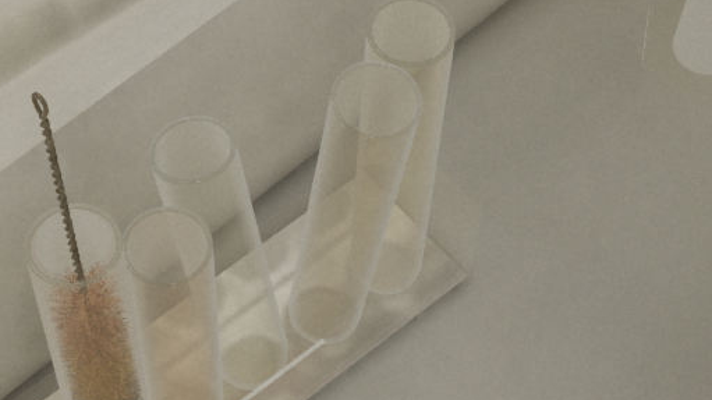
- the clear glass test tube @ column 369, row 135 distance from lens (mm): 567
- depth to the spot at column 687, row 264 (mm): 757
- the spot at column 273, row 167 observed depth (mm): 757
